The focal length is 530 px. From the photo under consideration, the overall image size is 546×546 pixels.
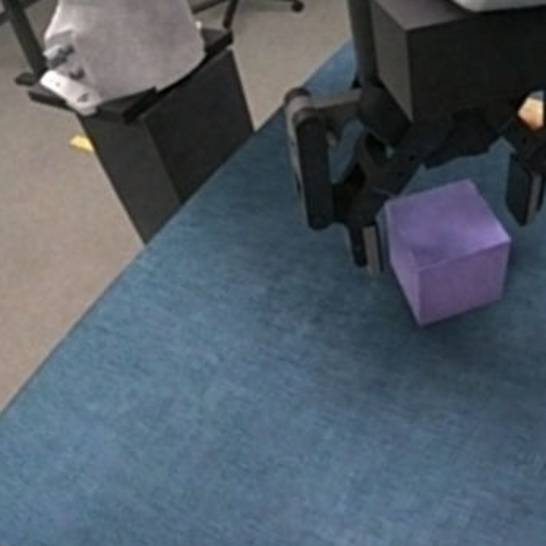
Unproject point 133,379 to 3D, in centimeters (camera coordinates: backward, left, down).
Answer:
(-30.1, 8.2, 6.3)

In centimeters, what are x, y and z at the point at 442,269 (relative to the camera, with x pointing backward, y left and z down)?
(-24.8, -8.2, -0.1)

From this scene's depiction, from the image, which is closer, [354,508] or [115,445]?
[354,508]

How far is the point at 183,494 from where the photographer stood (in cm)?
25.0

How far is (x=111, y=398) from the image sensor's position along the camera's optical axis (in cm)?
29.6

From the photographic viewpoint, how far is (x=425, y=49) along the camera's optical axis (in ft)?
0.35

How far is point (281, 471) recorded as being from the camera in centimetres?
24.8

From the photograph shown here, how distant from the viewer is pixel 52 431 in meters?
0.29

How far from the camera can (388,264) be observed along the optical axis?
0.31m

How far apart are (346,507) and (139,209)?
51.3cm

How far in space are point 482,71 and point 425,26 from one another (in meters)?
0.02

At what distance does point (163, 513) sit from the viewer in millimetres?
246

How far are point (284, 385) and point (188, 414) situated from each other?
0.179ft

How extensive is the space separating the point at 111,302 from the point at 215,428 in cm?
12.3

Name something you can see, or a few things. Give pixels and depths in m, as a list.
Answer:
- purple cube [441, 278]: 0.253 m

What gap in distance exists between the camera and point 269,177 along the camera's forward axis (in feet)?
1.28
